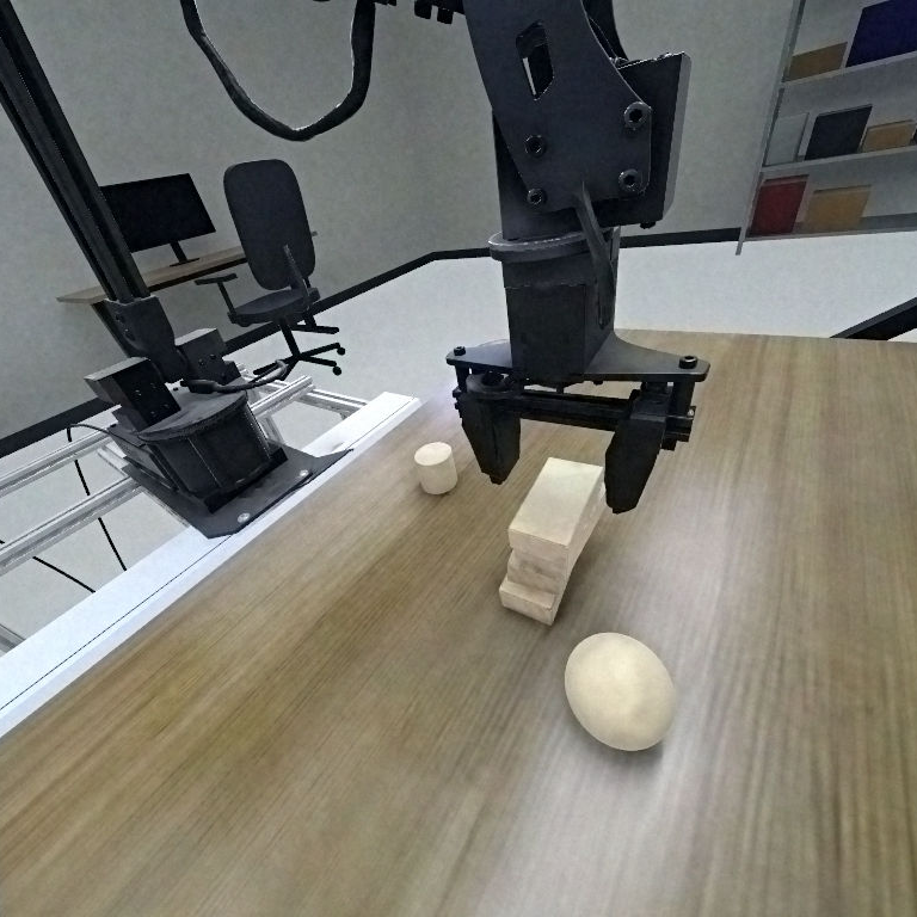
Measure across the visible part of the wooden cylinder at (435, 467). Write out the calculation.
Real span ≈ 4.1 cm
Opposite edges: (430, 442), (442, 493)
Span in the image = √((442 − 430)² + (493 − 442)²) = 52 px
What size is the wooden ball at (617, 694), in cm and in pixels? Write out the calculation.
Real span ≈ 4.0 cm
Opposite edges: (584, 728), (656, 655)
Span in the image = √((656 − 584)² + (728 − 655)²) = 103 px
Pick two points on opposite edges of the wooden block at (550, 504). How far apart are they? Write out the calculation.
Real span ≈ 3.2 cm
Opposite edges: (527, 495), (587, 519)
Span in the image = √((587 − 527)² + (519 − 495)²) = 65 px
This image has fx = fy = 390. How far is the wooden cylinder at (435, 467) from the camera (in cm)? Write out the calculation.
Depth = focal length × real span ÷ span in the image = 390 × 4.1 ÷ 52 = 30.7 cm
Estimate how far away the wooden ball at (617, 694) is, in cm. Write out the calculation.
Depth = focal length × real span ÷ span in the image = 390 × 4.0 ÷ 103 = 15.1 cm
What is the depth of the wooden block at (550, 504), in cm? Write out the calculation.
Depth = focal length × real span ÷ span in the image = 390 × 3.2 ÷ 65 = 19.2 cm
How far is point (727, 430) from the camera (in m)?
0.305
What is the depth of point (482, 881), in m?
0.139
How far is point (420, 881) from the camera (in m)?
0.142
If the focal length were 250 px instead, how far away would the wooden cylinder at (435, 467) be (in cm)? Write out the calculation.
Depth = focal length × real span ÷ span in the image = 250 × 4.1 ÷ 52 = 19.7 cm
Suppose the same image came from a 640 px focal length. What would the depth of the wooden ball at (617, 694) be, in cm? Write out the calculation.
Depth = focal length × real span ÷ span in the image = 640 × 4.0 ÷ 103 = 24.9 cm
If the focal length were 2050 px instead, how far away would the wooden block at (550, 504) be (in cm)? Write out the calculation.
Depth = focal length × real span ÷ span in the image = 2050 × 3.2 ÷ 65 = 100.9 cm
